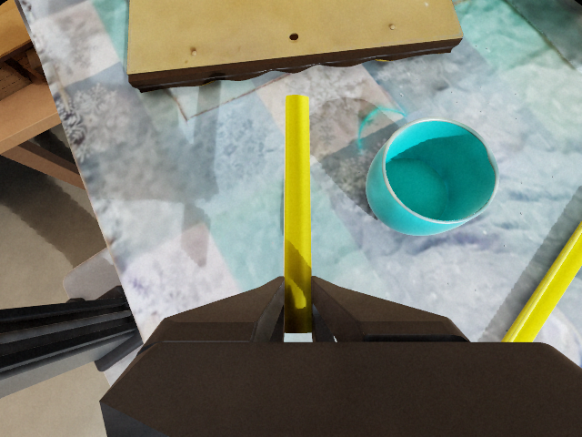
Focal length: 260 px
Prompt: fingertips to the yellow strip at pixel <547, 301> under 300mm? True or false?
Response: true

Prompt: How far is the turquoise round container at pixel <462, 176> in front of your fingers, counting only the gripper's forward direction? (Unit: millimetres)
Response: 89

Prompt: For alignment with the turquoise round container, how should the TCP move sideways and vertically in the tool frame? (Unit: millimetres) Use signs: + is right and down.
Response: [127, -43]

